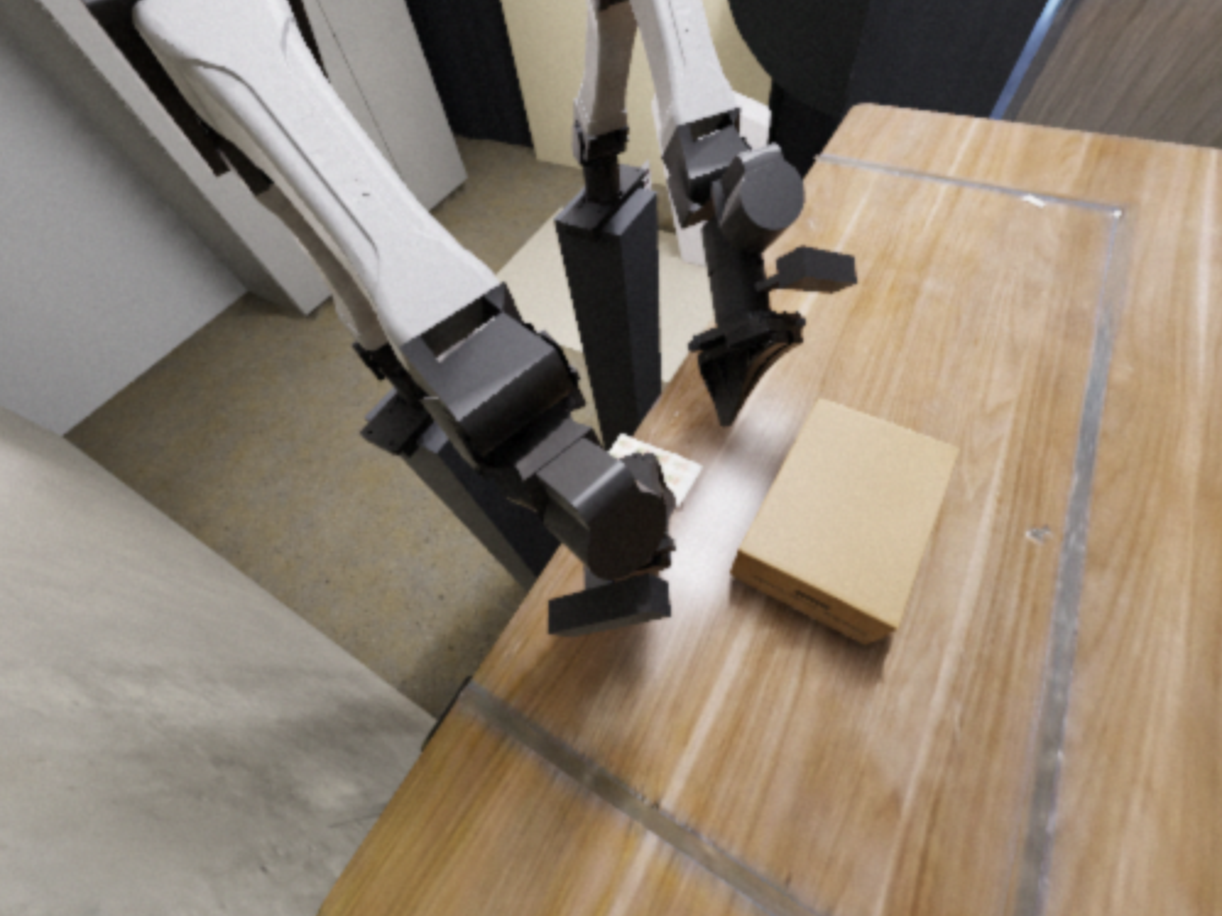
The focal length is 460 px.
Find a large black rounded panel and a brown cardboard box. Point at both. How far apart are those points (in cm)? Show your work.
Large black rounded panel: pixel (782, 6), depth ~ 137.1 cm
Brown cardboard box: pixel (875, 518), depth ~ 42.7 cm
Gap across the image ~ 151.6 cm
Depth gap = 137.1 - 42.7 = 94.4 cm
Distance = sqrt(gap across the image**2 + depth gap**2) = sqrt(151.6**2 + 94.4**2) = 178.6 cm
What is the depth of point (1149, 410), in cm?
53.0
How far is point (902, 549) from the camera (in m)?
0.41
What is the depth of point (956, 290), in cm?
64.9
